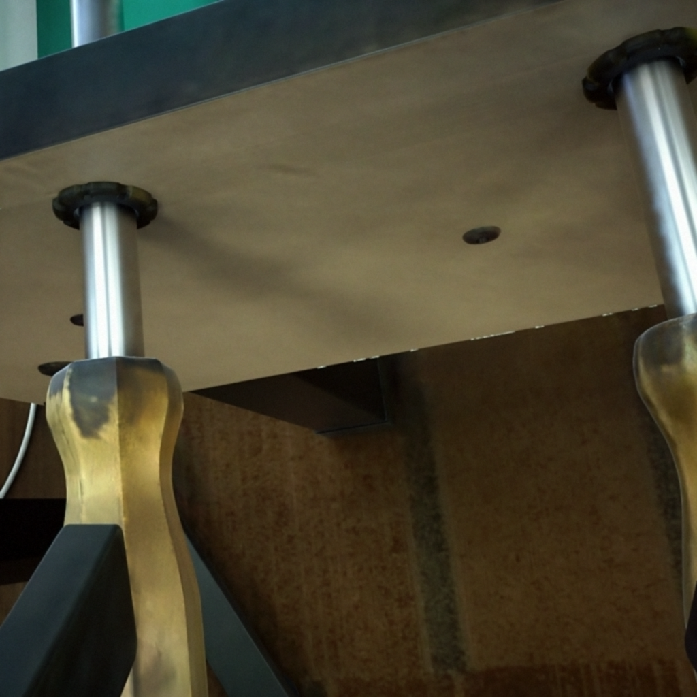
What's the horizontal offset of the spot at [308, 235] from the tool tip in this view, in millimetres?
23 left

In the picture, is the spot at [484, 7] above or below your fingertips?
Above.

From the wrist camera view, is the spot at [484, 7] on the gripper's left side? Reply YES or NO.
NO.

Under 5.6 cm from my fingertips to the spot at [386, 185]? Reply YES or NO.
NO.

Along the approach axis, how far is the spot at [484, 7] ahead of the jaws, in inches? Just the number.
3.1

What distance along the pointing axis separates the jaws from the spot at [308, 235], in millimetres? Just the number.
160

